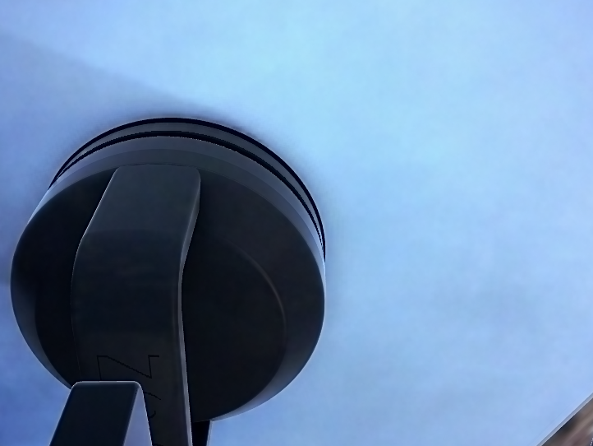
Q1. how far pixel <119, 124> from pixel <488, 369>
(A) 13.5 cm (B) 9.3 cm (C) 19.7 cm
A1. A

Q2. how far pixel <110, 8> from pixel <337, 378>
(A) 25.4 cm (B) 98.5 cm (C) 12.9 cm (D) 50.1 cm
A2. C

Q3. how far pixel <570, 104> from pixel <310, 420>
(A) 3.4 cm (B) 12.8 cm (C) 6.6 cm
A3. B

